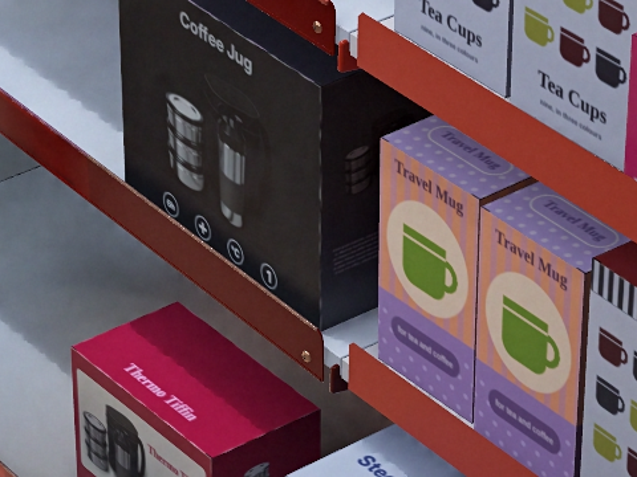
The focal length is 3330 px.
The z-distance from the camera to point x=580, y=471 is 2.69 m.
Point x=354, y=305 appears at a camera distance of 2.93 m.
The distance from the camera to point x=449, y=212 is 2.73 m.
